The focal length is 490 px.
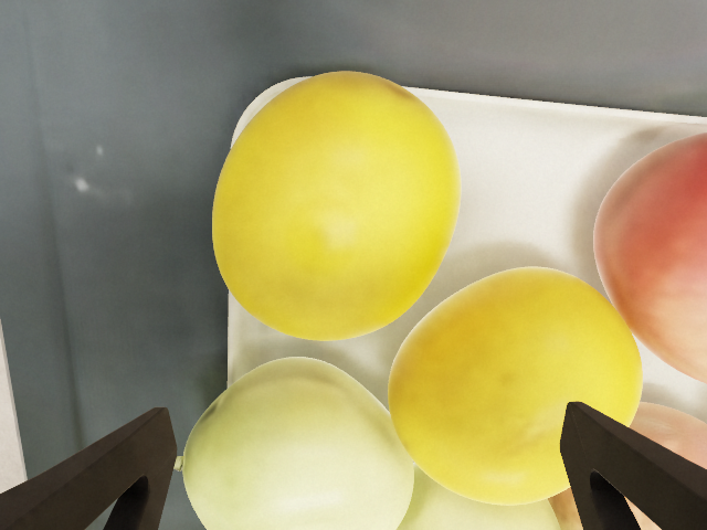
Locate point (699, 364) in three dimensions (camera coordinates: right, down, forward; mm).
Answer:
(110, 32, 156)

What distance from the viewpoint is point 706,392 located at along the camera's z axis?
0.726ft

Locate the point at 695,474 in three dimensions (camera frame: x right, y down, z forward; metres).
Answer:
(0.052, 0.032, 0.074)

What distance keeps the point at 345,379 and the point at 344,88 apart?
11.4 centimetres

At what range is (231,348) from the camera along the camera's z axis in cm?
20.9

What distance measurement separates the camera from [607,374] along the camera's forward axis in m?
0.15

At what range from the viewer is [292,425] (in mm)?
178

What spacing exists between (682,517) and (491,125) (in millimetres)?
150

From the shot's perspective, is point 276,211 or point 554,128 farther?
point 554,128

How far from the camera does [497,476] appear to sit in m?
0.15

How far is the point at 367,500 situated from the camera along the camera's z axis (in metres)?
0.17

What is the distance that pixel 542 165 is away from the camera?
195 millimetres

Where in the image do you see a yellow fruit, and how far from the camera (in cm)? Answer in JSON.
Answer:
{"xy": [453, 421], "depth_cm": 15.8}

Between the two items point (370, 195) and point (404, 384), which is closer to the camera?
point (370, 195)

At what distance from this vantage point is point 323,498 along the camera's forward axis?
0.17 metres

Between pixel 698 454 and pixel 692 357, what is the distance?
0.175 ft

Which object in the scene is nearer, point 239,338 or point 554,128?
point 554,128
